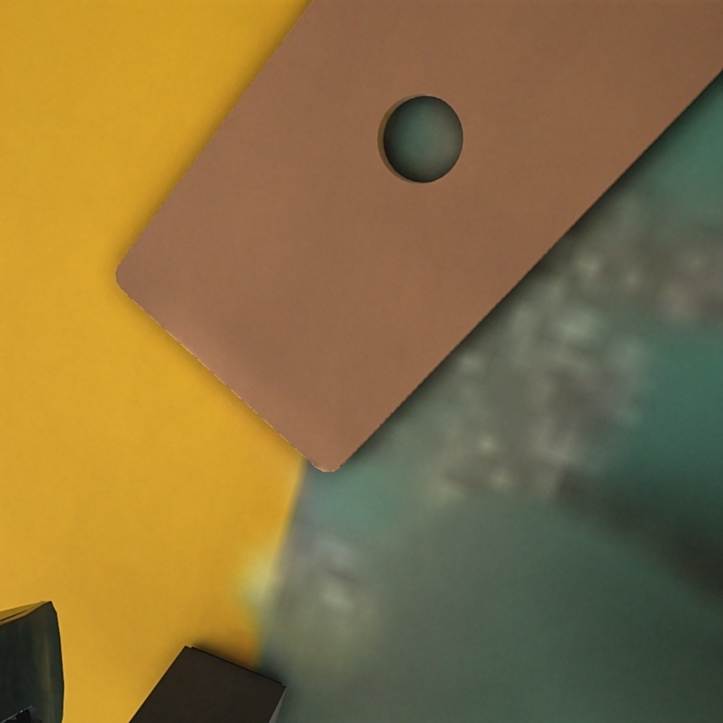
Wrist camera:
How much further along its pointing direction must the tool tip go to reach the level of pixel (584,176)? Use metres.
0.156 metres along the approach axis.

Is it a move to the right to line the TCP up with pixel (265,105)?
No.

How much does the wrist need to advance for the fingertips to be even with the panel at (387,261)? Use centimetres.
17.0 centimetres.

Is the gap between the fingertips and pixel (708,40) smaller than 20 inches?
Yes.

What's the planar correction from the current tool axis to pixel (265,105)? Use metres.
Go 0.036 metres to the left and 0.074 metres up.

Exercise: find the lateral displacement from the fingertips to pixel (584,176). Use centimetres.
5.7 centimetres to the right, roughly.

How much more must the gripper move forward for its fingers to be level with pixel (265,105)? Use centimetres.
Estimated 17.6 centimetres.

